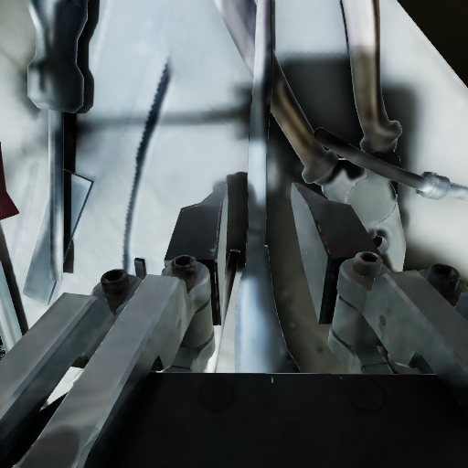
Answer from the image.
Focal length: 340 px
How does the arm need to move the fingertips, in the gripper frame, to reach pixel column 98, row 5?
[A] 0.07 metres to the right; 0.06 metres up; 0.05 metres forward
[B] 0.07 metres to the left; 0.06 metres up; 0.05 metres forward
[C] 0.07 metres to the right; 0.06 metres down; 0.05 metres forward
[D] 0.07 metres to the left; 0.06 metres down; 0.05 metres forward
B
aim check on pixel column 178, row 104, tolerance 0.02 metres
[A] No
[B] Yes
A
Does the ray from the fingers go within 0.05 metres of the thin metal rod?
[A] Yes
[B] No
A
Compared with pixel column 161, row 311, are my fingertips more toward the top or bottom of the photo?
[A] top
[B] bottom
A
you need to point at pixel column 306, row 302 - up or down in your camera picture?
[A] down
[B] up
A
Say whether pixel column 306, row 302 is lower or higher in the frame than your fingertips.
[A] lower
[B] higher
A
